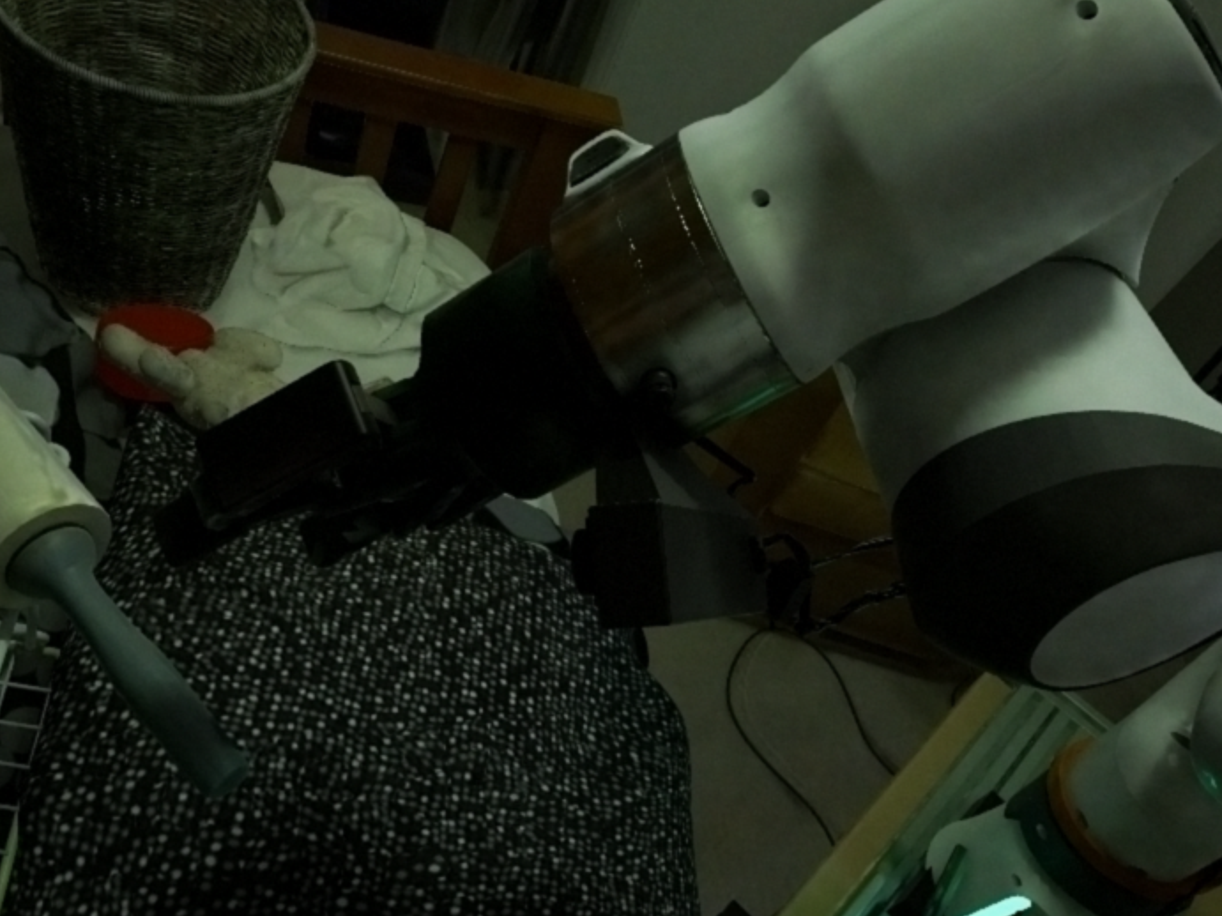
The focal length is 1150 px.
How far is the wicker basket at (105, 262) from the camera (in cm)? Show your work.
Physical span ≈ 23.7 cm
Edges: (11, 129), (284, 129)
Apparent span = 284 - 11 = 273 px
Distance from the camera = focal length × physical span / apparent span = 1150 × 23.7 / 273 = 99.8 cm
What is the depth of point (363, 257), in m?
1.227
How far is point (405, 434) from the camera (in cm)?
37.7
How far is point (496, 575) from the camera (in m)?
0.822
